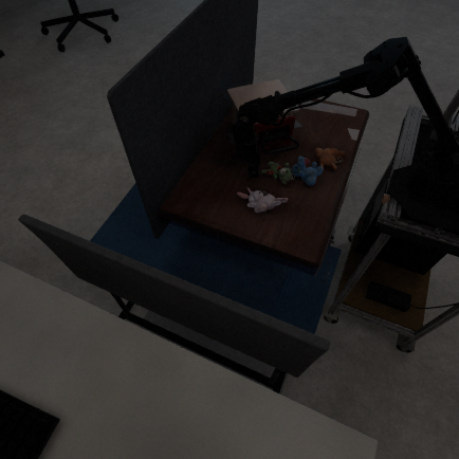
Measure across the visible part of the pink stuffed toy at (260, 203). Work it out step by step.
True size: about 5.4 cm
Endpoints: (258, 212), (263, 191)
Size in the image = sqrt((263 - 258)^2 + (212 - 191)^2) = 22 px
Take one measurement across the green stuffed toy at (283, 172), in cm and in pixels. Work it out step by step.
True size: about 7.9 cm
Endpoints: (267, 165), (294, 177)
Size in the image = sqrt((294 - 267)^2 + (177 - 165)^2) = 30 px
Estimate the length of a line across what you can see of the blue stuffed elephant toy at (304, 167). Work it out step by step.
True size: about 6.4 cm
Endpoints: (296, 162), (317, 176)
Size in the image = sqrt((317 - 296)^2 + (176 - 162)^2) = 25 px
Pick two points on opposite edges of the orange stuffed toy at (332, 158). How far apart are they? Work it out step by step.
True size: about 6.3 cm
Endpoints: (318, 157), (343, 160)
Size in the image = sqrt((343 - 318)^2 + (160 - 157)^2) = 25 px
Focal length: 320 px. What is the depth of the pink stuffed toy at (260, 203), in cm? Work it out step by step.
Depth = focal length * true size / size in the image = 320 * 5.4 / 22 = 78.5 cm
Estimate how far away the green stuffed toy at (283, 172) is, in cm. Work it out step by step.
Depth = focal length * true size / size in the image = 320 * 7.9 / 30 = 84.3 cm
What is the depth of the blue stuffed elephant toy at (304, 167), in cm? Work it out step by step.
Depth = focal length * true size / size in the image = 320 * 6.4 / 25 = 81.9 cm
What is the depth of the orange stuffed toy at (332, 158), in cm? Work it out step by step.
Depth = focal length * true size / size in the image = 320 * 6.3 / 25 = 80.6 cm
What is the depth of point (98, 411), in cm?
50.8
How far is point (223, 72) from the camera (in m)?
0.907
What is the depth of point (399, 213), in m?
0.745
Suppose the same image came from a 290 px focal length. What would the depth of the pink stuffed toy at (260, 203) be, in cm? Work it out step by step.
Depth = focal length * true size / size in the image = 290 * 5.4 / 22 = 71.2 cm
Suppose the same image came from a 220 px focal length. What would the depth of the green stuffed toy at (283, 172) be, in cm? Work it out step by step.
Depth = focal length * true size / size in the image = 220 * 7.9 / 30 = 57.9 cm
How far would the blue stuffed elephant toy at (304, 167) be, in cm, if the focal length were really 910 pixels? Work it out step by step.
Depth = focal length * true size / size in the image = 910 * 6.4 / 25 = 233.0 cm
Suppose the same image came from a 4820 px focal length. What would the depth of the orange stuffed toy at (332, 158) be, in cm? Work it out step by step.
Depth = focal length * true size / size in the image = 4820 * 6.3 / 25 = 1214.6 cm
